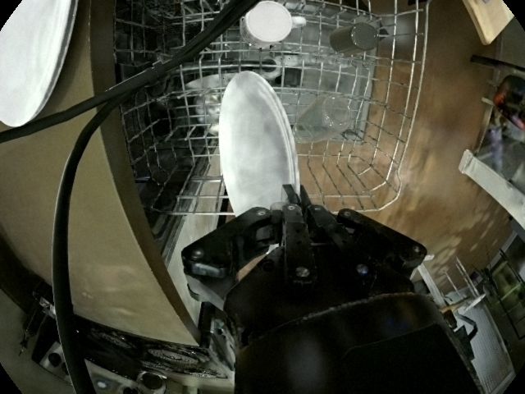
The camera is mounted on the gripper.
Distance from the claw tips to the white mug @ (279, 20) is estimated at 31.4 cm.
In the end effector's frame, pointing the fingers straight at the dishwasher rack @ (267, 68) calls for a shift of 0.3 cm left and 14.0 cm up.
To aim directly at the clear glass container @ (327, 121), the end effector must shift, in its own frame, up.
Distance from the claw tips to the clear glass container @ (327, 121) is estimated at 20.2 cm.
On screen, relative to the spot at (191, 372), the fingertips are higher.
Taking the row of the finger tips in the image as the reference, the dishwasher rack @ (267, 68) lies above it.
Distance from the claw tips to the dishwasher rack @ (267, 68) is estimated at 35.1 cm.
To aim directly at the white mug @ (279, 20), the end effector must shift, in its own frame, up.
